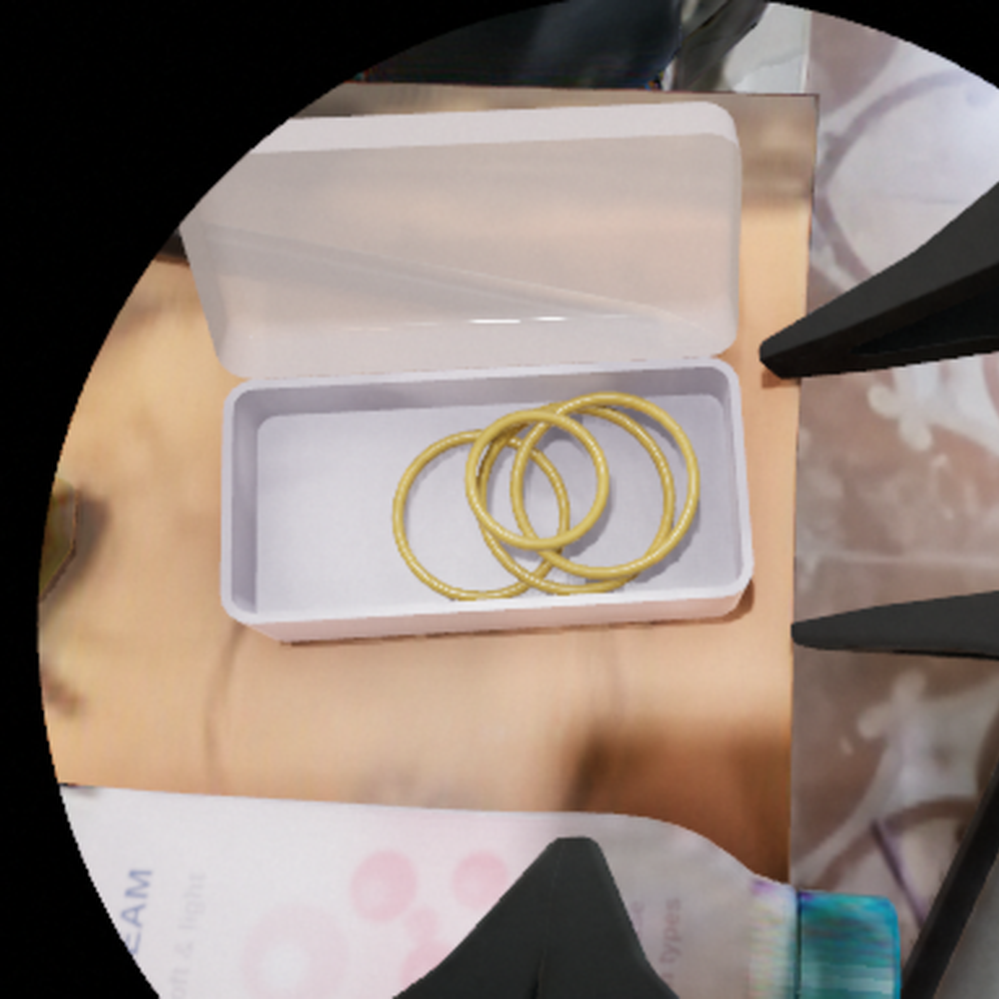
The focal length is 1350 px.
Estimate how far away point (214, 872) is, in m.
0.216
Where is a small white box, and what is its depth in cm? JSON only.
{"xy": [490, 545], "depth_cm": 22.3}
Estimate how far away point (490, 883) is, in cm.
21.3
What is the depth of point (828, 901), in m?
0.208
